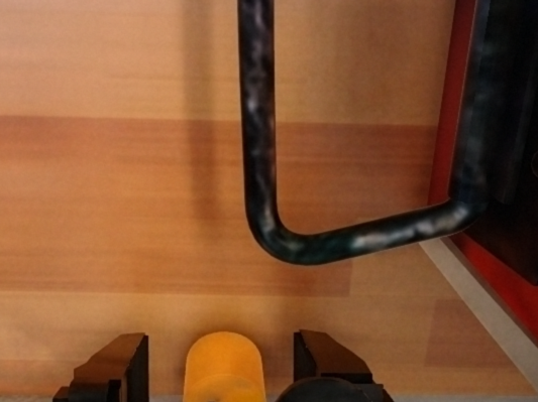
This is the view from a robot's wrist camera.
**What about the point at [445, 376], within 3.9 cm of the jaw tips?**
nope

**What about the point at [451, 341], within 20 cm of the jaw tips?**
yep

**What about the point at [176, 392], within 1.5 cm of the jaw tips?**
nope

